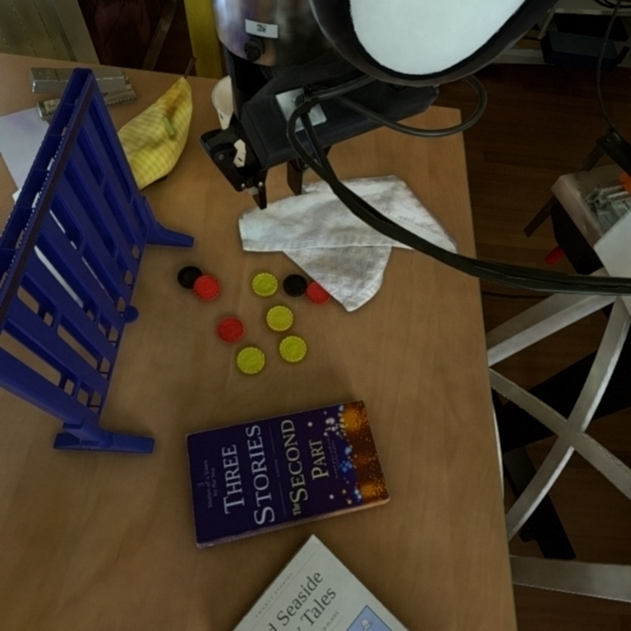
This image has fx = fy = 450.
**What's the distance from my viewpoint to the yellow cloth pouch at pixel (164, 131) in centimetres? Reply in plain English.**
The range from the camera to the yellow cloth pouch at pixel (164, 131) is 61.5 cm.

**How far from the camera would you say the chair at pixel (596, 381) is in centimetres? Reply in plain English.**
The distance between the camera and the chair at pixel (596, 381) comes out to 55.6 cm.

**Can you tell how far pixel (308, 524) is from the camera in centimetres? Reply in plain English.**
Looking through the camera, pixel (308, 524) is about 45.4 cm away.

**distance camera pixel (521, 296)
(Unit: centimetres) Reply in plain English.**
Pixel (521, 296) has a depth from the camera of 134.0 cm.

